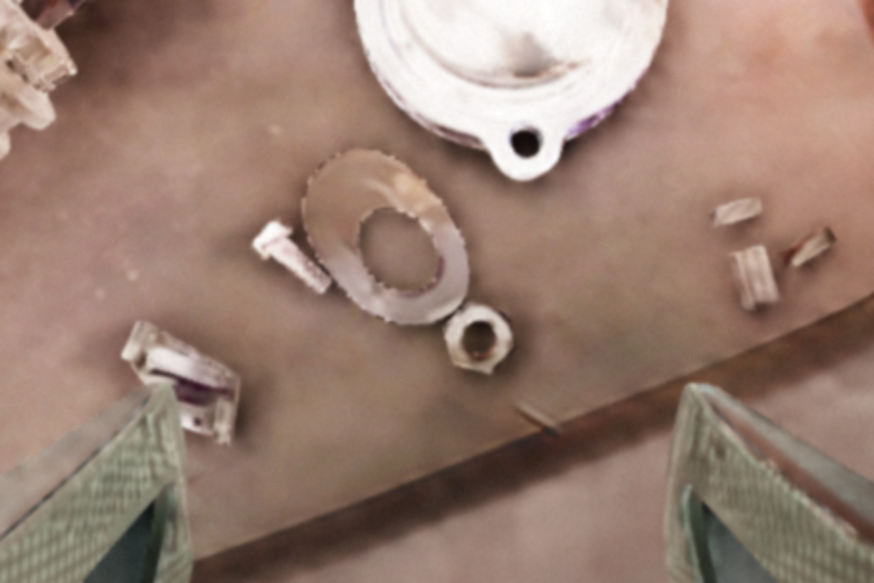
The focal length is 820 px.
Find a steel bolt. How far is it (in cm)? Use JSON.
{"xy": [307, 270], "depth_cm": 21.2}
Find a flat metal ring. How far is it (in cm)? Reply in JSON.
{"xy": [366, 181], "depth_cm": 21.6}
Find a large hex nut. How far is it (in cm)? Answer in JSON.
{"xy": [503, 320], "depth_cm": 21.1}
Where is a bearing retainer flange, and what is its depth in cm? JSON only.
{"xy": [451, 58], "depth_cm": 20.2}
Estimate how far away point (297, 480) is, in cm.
21.8
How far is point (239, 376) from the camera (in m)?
0.21
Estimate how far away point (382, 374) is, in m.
0.22
